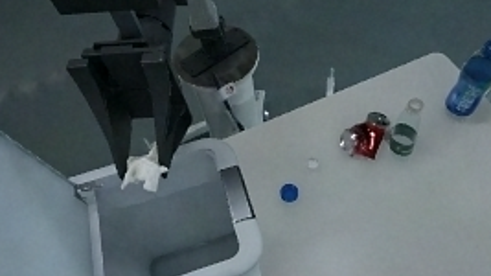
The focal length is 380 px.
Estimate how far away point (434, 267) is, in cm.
74.9
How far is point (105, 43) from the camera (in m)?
0.349
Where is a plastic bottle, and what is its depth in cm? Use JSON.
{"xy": [479, 67], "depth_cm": 76.8}
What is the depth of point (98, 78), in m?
0.358
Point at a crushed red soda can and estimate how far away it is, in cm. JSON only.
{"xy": [355, 142], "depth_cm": 84.4}
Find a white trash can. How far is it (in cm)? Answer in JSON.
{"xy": [129, 258], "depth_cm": 68.2}
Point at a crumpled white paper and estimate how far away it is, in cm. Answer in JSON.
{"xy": [153, 170], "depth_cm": 37.8}
